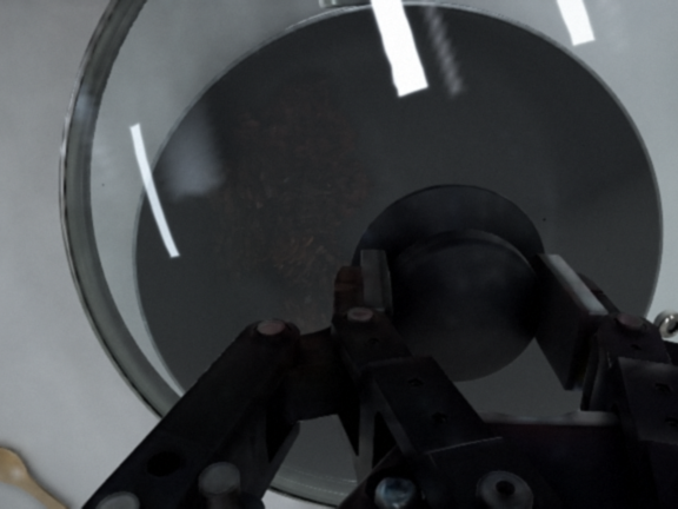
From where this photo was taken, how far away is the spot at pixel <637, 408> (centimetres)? 9.0
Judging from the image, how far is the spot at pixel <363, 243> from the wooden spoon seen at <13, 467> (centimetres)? 40.6
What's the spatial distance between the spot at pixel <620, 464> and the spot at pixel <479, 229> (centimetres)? 8.6
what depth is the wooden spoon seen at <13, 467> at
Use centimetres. 44.7
